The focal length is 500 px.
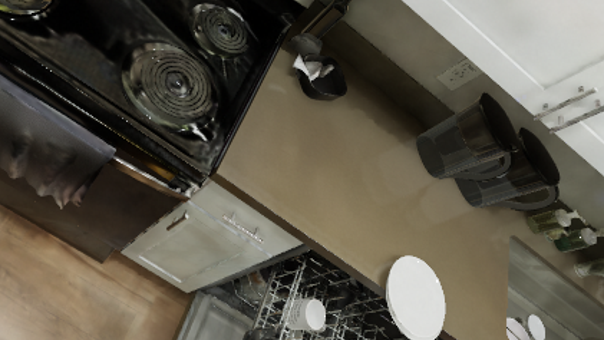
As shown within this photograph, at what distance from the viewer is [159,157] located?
1138mm

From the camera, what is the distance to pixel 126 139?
1.101m

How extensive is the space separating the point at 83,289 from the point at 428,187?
123.3 cm

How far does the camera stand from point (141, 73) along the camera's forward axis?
111.3 cm

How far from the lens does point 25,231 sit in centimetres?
167.6

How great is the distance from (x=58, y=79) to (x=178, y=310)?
117.6 centimetres

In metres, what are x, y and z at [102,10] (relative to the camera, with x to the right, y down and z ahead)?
(-0.477, -0.381, 1.123)

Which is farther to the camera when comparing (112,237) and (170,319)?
(170,319)

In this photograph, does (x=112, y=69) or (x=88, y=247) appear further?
(x=88, y=247)

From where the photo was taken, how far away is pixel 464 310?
4.876 ft

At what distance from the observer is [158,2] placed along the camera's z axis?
1235 millimetres

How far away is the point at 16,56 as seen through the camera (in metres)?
0.981

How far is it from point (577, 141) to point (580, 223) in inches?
31.38

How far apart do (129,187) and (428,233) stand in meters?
0.863

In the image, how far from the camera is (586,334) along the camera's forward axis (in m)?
2.129

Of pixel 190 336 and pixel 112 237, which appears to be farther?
pixel 190 336

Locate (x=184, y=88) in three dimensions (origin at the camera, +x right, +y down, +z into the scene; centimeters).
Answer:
(-28.7, -19.9, 117.4)
